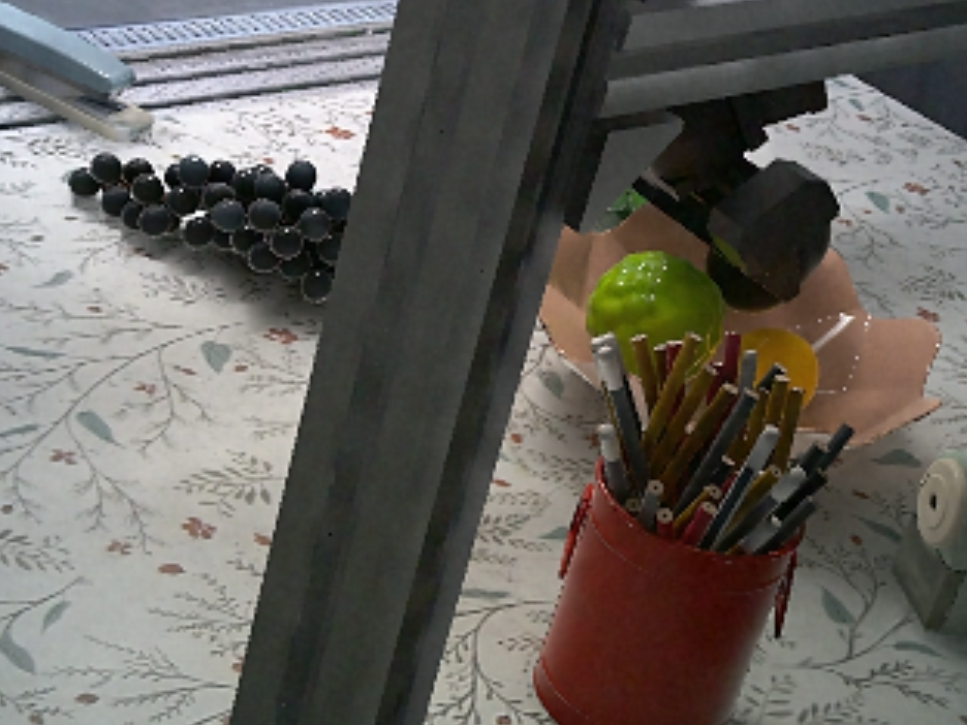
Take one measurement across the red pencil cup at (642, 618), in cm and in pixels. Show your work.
True size ~ 8.9 cm
Endpoints: (561, 591), (752, 655)
Size in the image = sqrt((752 - 561)**2 + (655 - 591)**2) = 201 px
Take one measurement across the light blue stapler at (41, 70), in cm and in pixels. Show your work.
True size ~ 4.7 cm
Endpoints: (28, 98), (61, 31)
Size in the image = sqrt((61 - 28)**2 + (98 - 31)**2) = 75 px
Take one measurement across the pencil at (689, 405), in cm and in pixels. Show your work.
True size ~ 5.7 cm
Endpoints: (651, 473), (712, 365)
Size in the image = sqrt((712 - 651)**2 + (473 - 365)**2) = 124 px
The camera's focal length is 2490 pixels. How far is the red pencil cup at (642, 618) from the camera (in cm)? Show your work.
Distance from the camera = focal length * true size / size in the image = 2490 * 8.9 / 201 = 110.3 cm
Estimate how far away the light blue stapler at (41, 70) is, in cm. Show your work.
Distance from the camera = focal length * true size / size in the image = 2490 * 4.7 / 75 = 156.0 cm
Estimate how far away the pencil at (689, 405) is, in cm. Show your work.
Distance from the camera = focal length * true size / size in the image = 2490 * 5.7 / 124 = 114.5 cm
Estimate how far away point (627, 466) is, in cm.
111.4
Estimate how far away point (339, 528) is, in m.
0.67
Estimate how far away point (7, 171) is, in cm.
146.8
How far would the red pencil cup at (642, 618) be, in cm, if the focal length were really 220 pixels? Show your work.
Distance from the camera = focal length * true size / size in the image = 220 * 8.9 / 201 = 9.7 cm
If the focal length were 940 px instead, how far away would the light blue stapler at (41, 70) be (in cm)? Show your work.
Distance from the camera = focal length * true size / size in the image = 940 * 4.7 / 75 = 58.9 cm
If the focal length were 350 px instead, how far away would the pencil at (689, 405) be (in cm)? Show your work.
Distance from the camera = focal length * true size / size in the image = 350 * 5.7 / 124 = 16.1 cm
